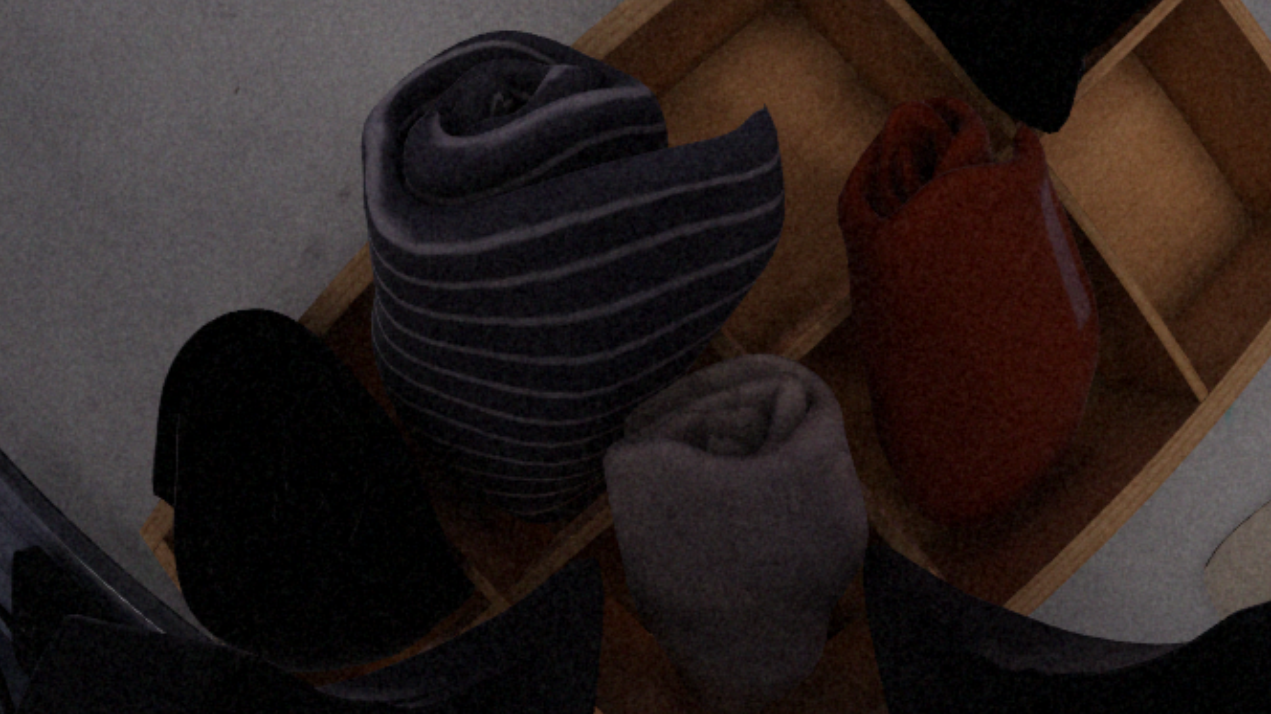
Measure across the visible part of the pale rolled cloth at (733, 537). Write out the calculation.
Actual size ~ 4.7 cm
Opposite edges: (624, 564), (865, 505)
Size in pixels = sqrt((865 - 624)**2 + (564 - 505)**2) = 248 px
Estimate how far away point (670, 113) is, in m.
0.184
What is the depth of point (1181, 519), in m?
0.193
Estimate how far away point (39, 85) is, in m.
0.190
